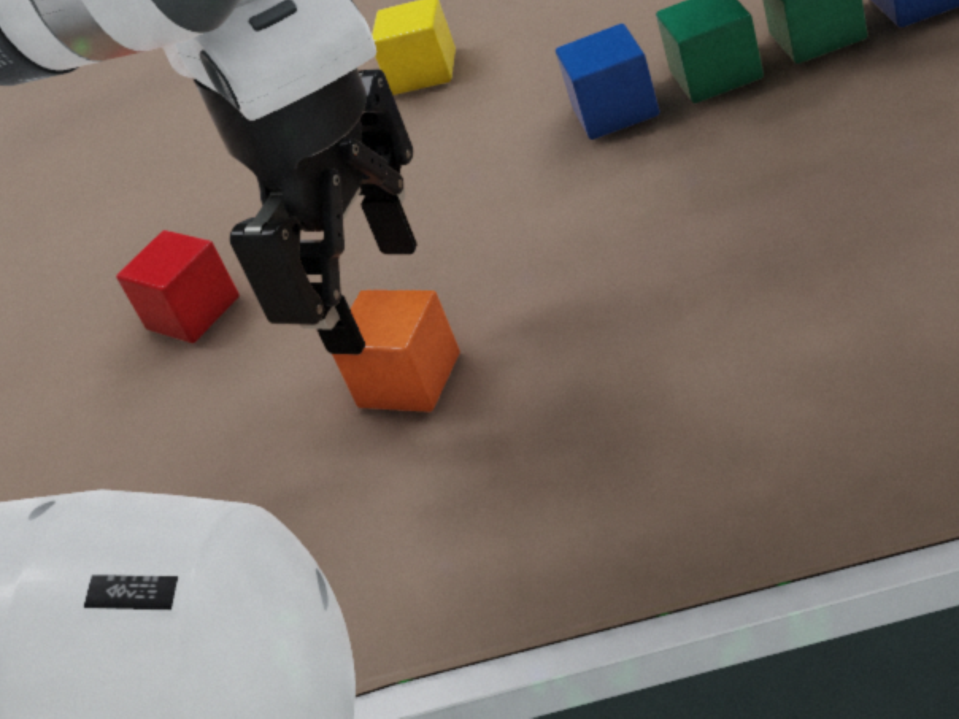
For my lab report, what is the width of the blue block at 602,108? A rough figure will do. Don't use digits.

Six centimetres.

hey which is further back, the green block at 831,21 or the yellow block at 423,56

The yellow block.

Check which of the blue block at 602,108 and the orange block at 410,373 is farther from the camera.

The blue block.

